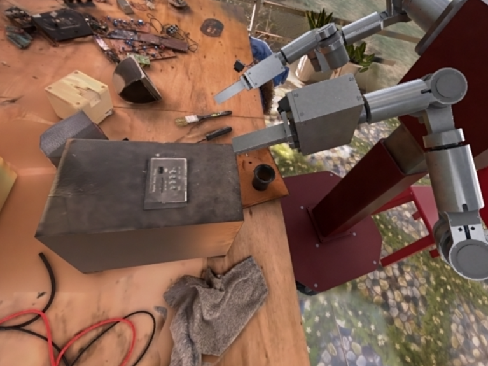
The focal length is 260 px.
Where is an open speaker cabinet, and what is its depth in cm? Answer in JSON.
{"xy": [167, 218], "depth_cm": 36.5}
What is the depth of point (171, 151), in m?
0.430
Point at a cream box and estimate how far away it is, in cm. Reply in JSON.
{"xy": [91, 92], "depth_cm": 62.5}
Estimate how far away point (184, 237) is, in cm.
40.9
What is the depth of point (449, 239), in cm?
40.8
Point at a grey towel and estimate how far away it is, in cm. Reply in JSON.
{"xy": [196, 306], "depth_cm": 47.6}
